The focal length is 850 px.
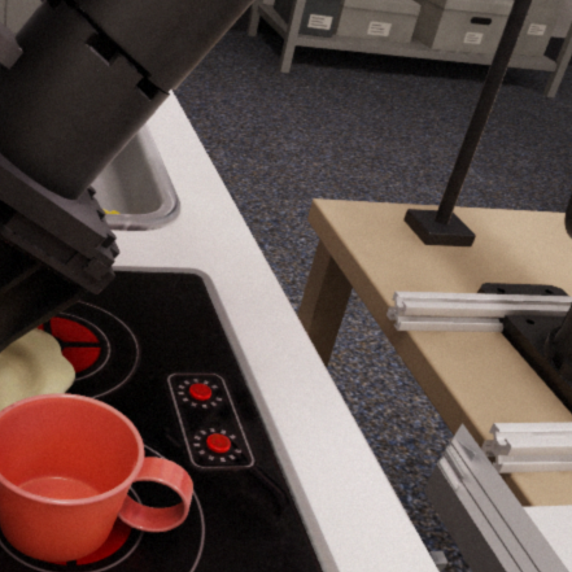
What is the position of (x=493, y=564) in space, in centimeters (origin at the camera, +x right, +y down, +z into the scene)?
(9.3, 12.8, 39.9)

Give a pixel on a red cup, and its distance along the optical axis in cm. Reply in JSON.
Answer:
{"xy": [39, 500], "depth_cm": 27.3}

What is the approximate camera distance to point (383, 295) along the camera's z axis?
2.067 feet

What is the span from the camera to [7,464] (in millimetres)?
313

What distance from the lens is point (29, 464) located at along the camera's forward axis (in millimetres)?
324

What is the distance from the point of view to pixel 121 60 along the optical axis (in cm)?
29.0

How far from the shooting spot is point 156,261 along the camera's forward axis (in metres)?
0.515

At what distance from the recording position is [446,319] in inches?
23.79

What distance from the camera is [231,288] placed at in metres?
0.507

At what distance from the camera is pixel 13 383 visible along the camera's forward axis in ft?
1.236
